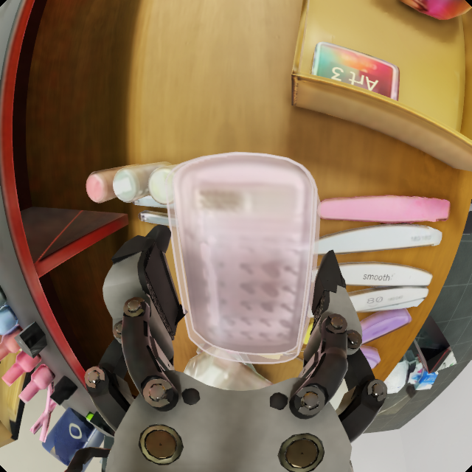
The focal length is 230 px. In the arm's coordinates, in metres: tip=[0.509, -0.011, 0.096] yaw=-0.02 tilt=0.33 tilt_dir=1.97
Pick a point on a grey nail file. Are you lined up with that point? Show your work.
Grey nail file: pixel (372, 238)
Where the gripper would land: (248, 250)
Gap right in the image: about 0.128 m
Gap up in the image: about -0.027 m, after correcting for the viewing angle (in raw pixels, the point is above the landing spot)
Image right, in the arm's axes = (cos(yaw), sin(yaw)) = (cos(-0.02), sin(-0.02)) = (1.000, -0.020)
Image up, in the arm's axes = (-sin(yaw), cos(yaw)) = (0.020, 1.000)
Move = gap right * image right + gap up * image up = 0.128 * (1.000, -0.020) + (-0.027) * (0.020, 1.000) = (0.127, -0.030) m
New position = tip + move = (0.509, -0.011) + (0.127, -0.030) = (0.636, -0.041) m
Length of the move = sqrt(0.127^2 + (-0.030)^2) = 0.130 m
Lined up (within 0.02 m)? 0.130 >= 0.02, so no
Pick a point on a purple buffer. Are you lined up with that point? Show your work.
Purple buffer: pixel (374, 326)
Where the gripper would land: (248, 250)
Gap right in the image: about 0.162 m
Gap up in the image: about -0.146 m
Image right, in the arm's axes = (cos(yaw), sin(yaw)) = (cos(-0.02), sin(-0.02)) = (1.000, -0.020)
Image up, in the arm's axes = (-sin(yaw), cos(yaw)) = (0.020, 1.000)
Move = gap right * image right + gap up * image up = 0.162 * (1.000, -0.020) + (-0.146) * (0.020, 1.000) = (0.159, -0.149) m
New position = tip + move = (0.509, -0.011) + (0.159, -0.149) = (0.668, -0.160) m
Length of the move = sqrt(0.159^2 + (-0.149)^2) = 0.218 m
Lined up (within 0.02 m)? 0.218 >= 0.02, so no
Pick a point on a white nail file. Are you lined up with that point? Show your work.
White nail file: pixel (364, 277)
Where the gripper would land: (248, 250)
Gap right in the image: about 0.130 m
Gap up in the image: about -0.079 m
Image right, in the arm's axes = (cos(yaw), sin(yaw)) = (cos(-0.02), sin(-0.02)) = (1.000, -0.020)
Image up, in the arm's axes = (-sin(yaw), cos(yaw)) = (0.020, 1.000)
Move = gap right * image right + gap up * image up = 0.130 * (1.000, -0.020) + (-0.079) * (0.020, 1.000) = (0.128, -0.082) m
New position = tip + move = (0.509, -0.011) + (0.128, -0.082) = (0.637, -0.093) m
Length of the move = sqrt(0.128^2 + (-0.082)^2) = 0.152 m
Lined up (within 0.02 m)? 0.152 >= 0.02, so no
